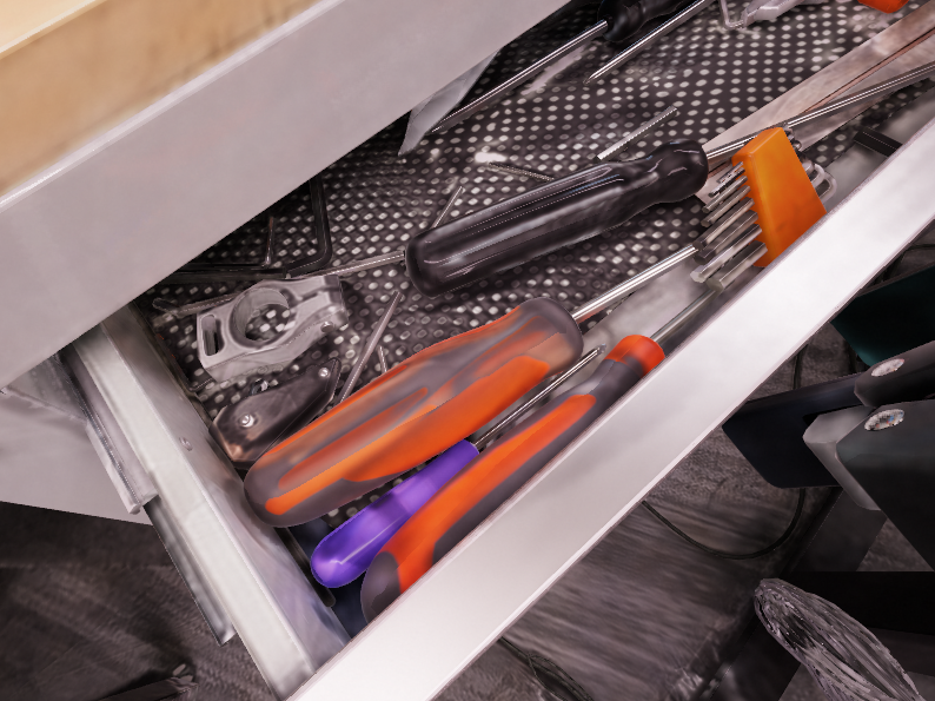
Hey, how wide's the grey metal clamp at [237, 351]? It measures about 31 millimeters.
Need the grey metal clamp at [237, 351]'s length. 54 millimeters, roughly.
How far would I have to move to get from the grey metal clamp at [237, 351] to the black handled screwdriver at [546, 216] in a straight line? 115 millimeters
